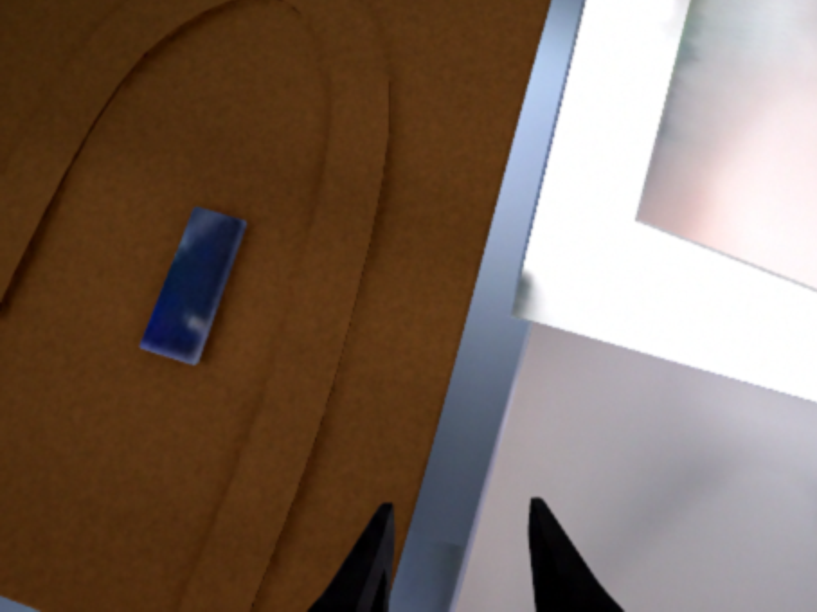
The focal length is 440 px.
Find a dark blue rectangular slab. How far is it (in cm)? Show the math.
Position in the image: (175, 303)
Edges: (168, 356), (219, 212)
Apparent size = sqrt((219 - 168)^2 + (356 - 212)^2) = 153 px
Real size ≈ 5.8 cm
Distance = focal length * real size / apparent size = 440 * 5.8 / 153 = 16.7 cm
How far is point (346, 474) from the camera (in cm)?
16.4
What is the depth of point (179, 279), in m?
0.17
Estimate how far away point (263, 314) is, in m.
0.17
